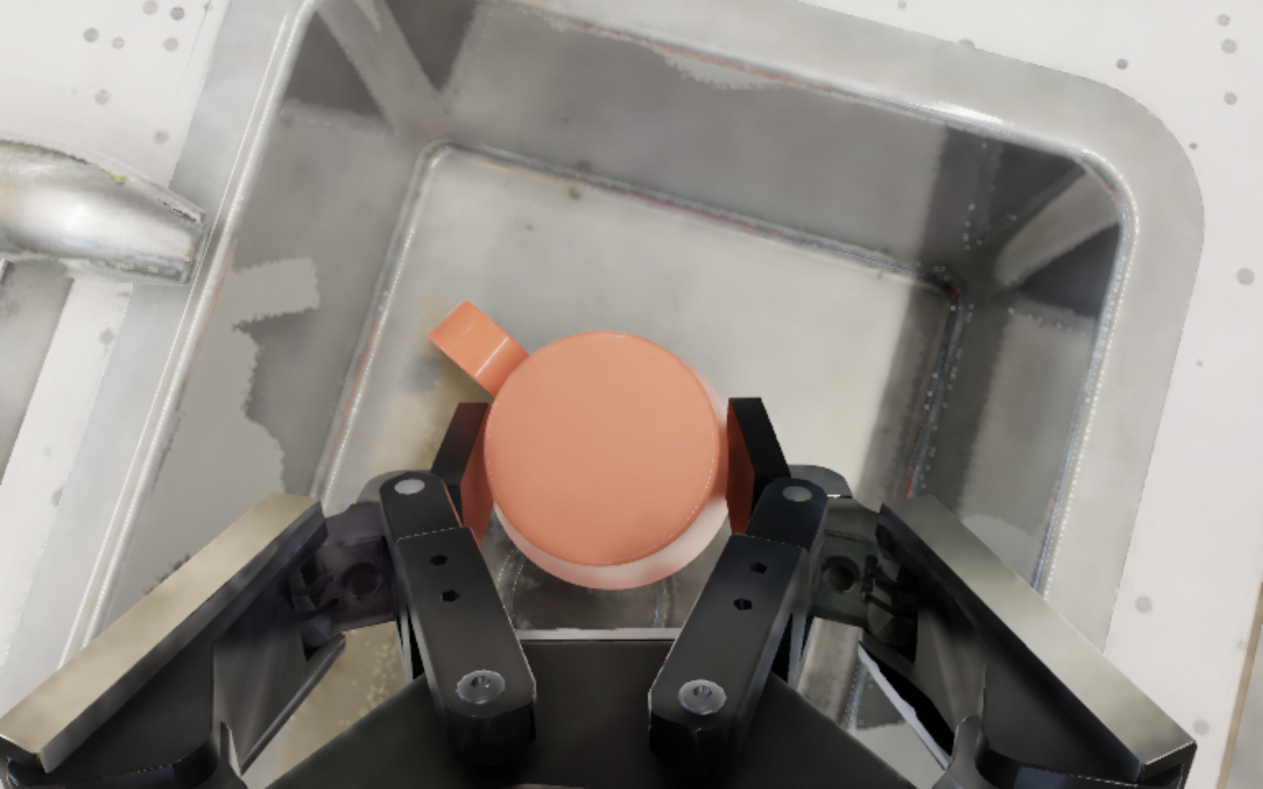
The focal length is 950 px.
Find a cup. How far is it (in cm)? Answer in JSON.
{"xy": [561, 452], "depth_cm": 18.0}
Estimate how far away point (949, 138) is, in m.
0.180
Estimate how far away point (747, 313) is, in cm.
24.3
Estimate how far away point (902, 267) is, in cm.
24.1
